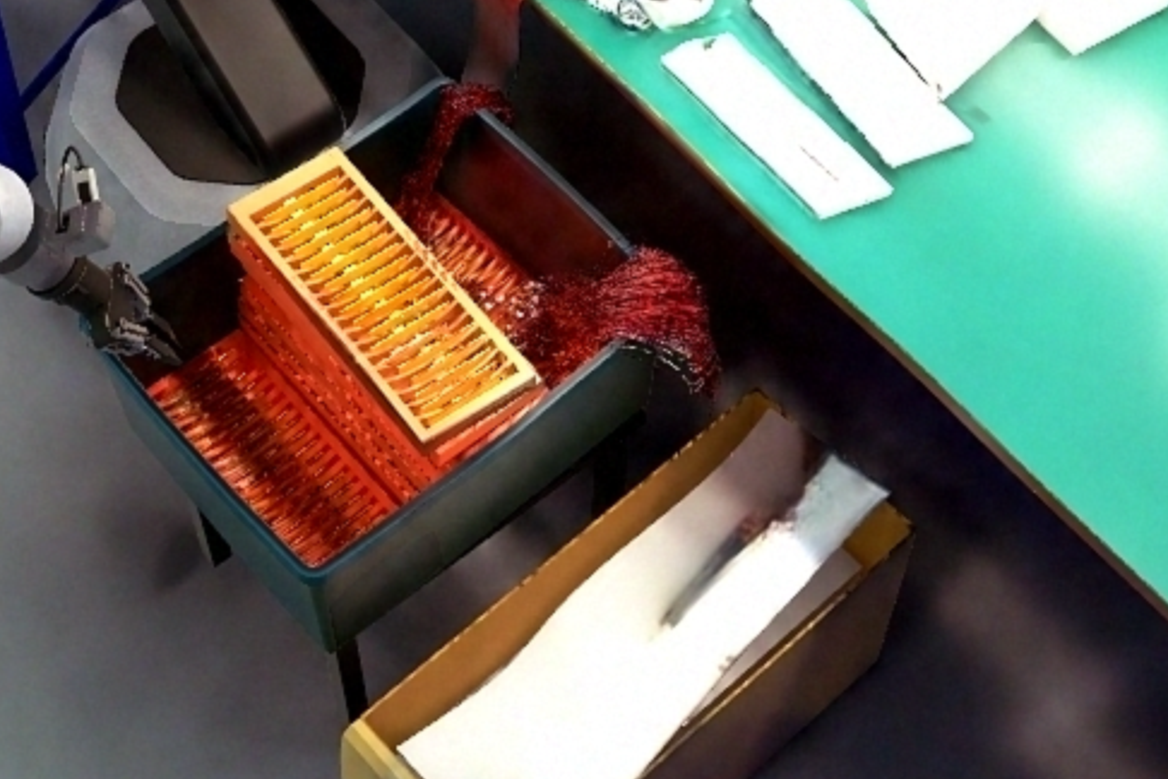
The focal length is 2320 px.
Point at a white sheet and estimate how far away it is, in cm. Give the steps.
Pixel: (640, 635)
Edges: (597, 570), (708, 692)
Size in the image = sqrt((708 - 597)^2 + (692 - 570)^2) = 165 px
Actual size: about 19.4 cm
Depth = focal length * actual size / size in the image = 2320 * 19.4 / 165 = 272.8 cm
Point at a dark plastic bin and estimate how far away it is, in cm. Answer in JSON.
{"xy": [592, 409], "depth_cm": 263.5}
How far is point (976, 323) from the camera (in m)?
2.338
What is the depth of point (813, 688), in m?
2.794
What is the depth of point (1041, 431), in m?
2.266
